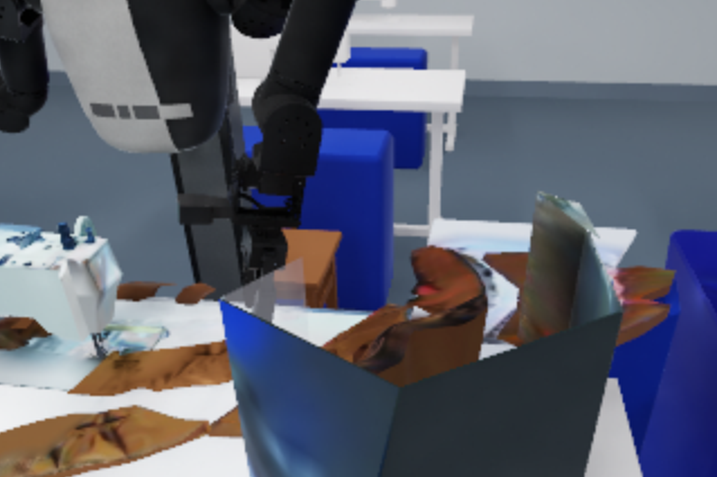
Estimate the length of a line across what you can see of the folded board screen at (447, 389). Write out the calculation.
Physical size ~ 44.4 cm
Opposite edges: (247, 456), (617, 333)
Size in pixels = sqrt((617 - 247)**2 + (456 - 333)**2) = 390 px
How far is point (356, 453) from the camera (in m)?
0.62
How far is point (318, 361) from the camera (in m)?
0.62
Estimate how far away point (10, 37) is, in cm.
112.5
